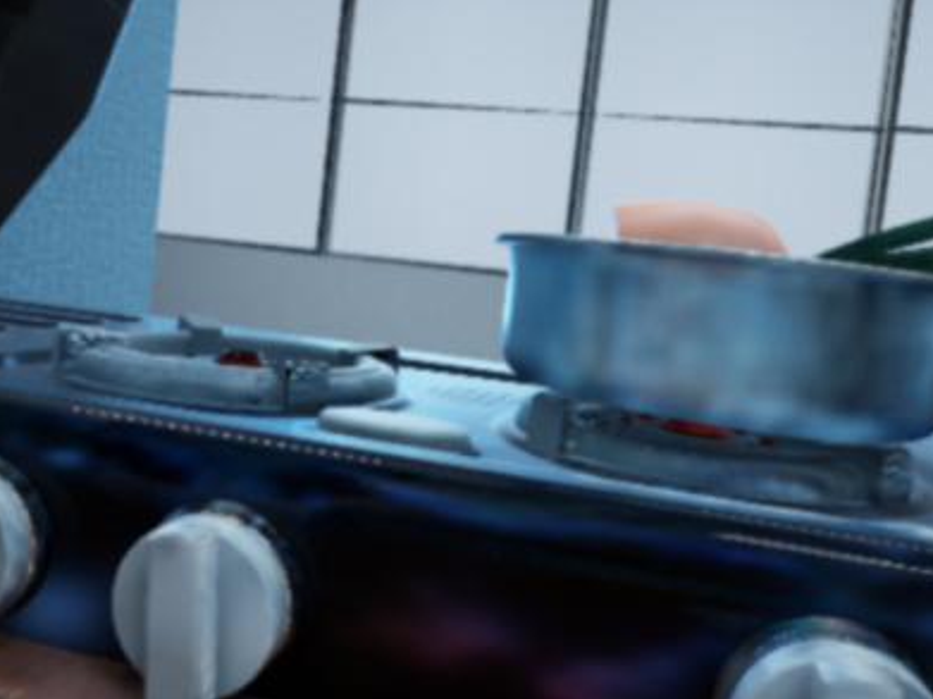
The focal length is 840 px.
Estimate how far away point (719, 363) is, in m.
0.139
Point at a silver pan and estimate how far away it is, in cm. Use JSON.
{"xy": [769, 323], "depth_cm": 13.7}
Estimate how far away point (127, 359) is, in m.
0.182
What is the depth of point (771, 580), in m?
0.120
